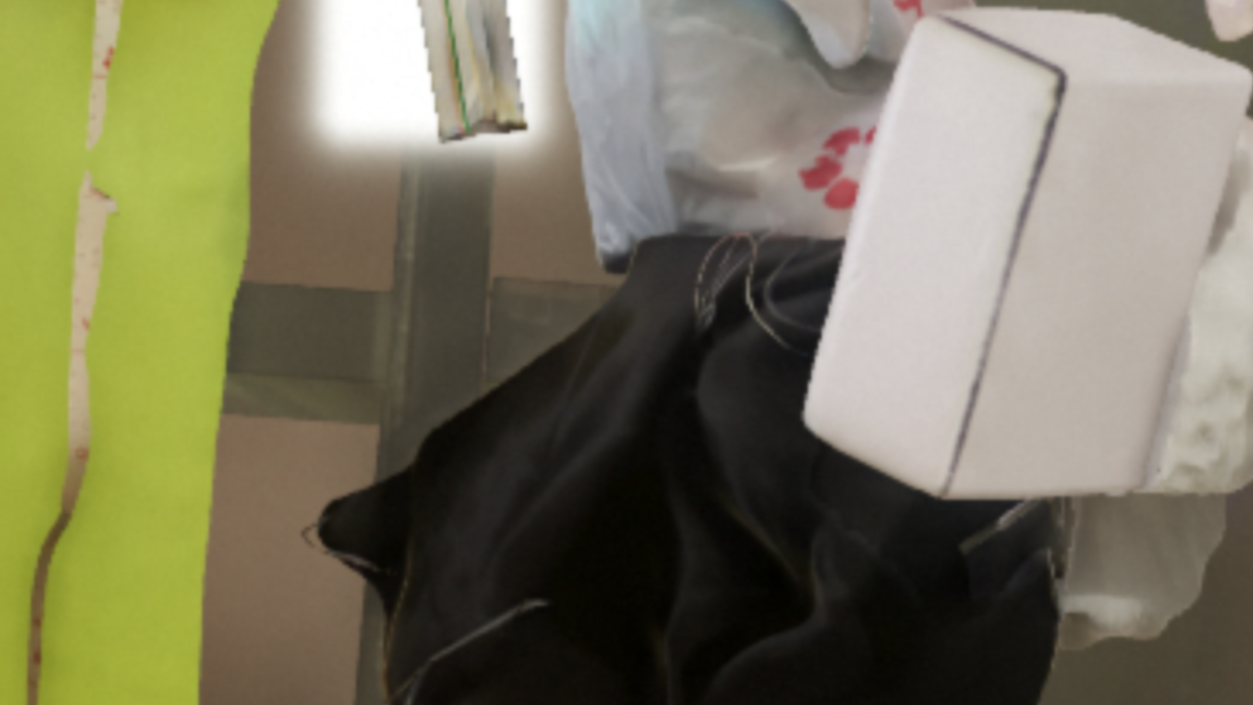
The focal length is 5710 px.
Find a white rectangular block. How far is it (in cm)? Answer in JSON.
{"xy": [970, 364], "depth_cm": 149.9}
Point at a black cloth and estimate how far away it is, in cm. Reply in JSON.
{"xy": [570, 569], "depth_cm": 160.1}
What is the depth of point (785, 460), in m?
1.573
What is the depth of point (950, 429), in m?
1.504
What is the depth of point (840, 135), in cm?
159.4
